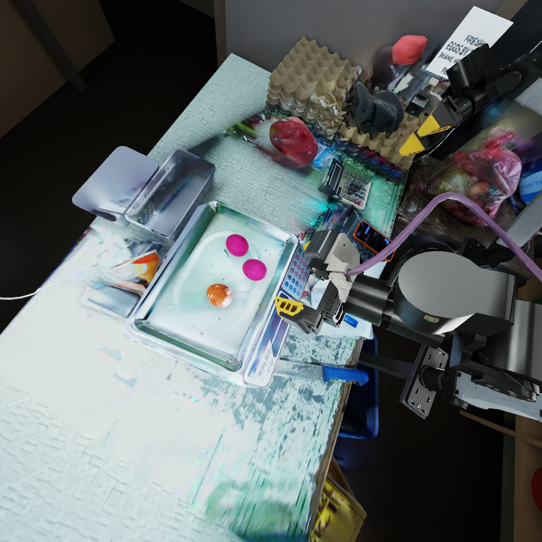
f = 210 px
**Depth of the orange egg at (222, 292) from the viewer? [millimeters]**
385

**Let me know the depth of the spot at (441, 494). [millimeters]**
1320

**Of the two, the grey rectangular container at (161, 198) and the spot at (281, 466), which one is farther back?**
grey rectangular container at (161, 198)

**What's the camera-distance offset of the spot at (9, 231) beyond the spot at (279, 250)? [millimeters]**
768

